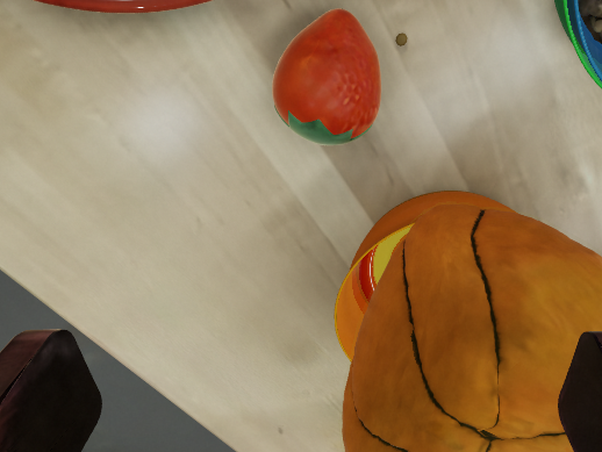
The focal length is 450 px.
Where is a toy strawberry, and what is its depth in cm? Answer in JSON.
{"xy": [313, 85], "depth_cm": 16.3}
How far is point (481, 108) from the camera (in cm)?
21.1
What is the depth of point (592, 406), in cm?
7.2
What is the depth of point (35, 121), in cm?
21.3
